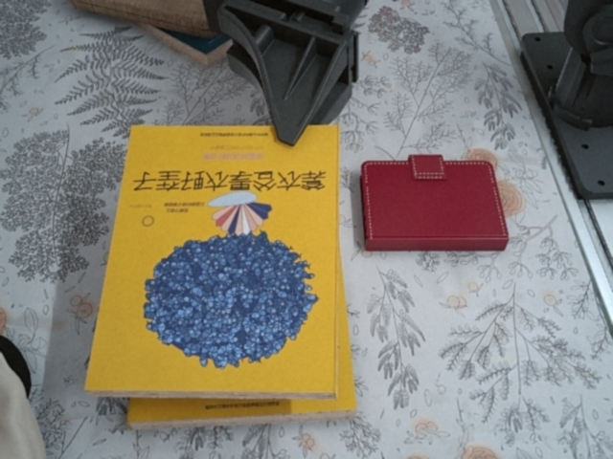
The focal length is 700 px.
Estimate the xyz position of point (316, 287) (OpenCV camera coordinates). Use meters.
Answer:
(0.006, 0.034, 0.419)

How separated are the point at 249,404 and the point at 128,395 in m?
0.08

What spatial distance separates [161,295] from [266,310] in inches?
2.56

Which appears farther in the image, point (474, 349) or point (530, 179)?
point (530, 179)

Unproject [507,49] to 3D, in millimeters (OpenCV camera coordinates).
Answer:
(194, -175, 681)

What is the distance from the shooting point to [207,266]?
431mm

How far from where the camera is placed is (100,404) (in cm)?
45.5

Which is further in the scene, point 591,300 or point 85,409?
point 591,300

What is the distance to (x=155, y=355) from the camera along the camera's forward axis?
40.5 cm

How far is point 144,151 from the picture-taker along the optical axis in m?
0.47

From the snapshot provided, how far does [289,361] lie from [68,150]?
0.995 ft

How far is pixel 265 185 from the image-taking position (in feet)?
1.50

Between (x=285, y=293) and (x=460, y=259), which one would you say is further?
(x=460, y=259)

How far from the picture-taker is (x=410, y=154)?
1.863 feet

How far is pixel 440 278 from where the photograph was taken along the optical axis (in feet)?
1.69

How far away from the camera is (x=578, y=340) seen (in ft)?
1.60

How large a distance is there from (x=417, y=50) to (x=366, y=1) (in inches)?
5.39
